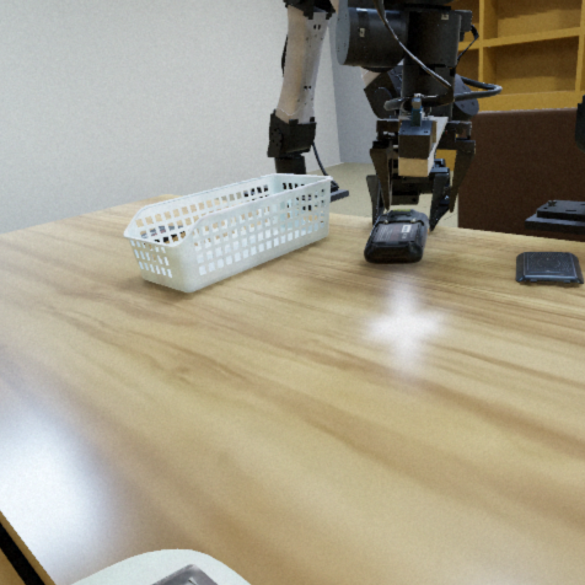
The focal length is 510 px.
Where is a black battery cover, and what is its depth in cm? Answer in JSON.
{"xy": [561, 268], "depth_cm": 51.4}
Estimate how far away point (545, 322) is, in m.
0.429
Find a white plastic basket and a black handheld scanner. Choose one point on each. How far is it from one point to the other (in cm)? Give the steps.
White plastic basket: at (259, 242), depth: about 62.5 cm
Black handheld scanner: at (375, 250), depth: about 58.6 cm
Offset in the image plane: about 14.0 cm
Depth offset = 62.5 - 58.6 = 3.9 cm
Distance = sqrt(offset in the image plane^2 + depth offset^2) = sqrt(14.0^2 + 3.9^2) = 14.5 cm
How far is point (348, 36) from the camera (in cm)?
49.6
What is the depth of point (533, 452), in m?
0.287
